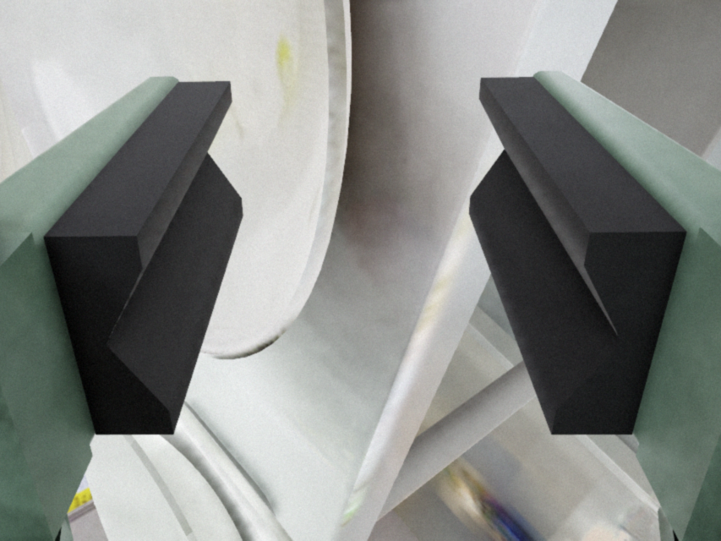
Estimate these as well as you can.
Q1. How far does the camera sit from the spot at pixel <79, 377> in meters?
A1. Roughly 0.059 metres.

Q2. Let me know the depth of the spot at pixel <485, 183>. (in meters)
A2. 0.101 metres or so.

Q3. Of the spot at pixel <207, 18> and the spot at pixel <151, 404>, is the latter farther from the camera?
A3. nope

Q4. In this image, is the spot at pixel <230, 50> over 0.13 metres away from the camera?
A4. yep

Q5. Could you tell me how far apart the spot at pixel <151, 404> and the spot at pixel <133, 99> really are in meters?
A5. About 0.042 metres apart.

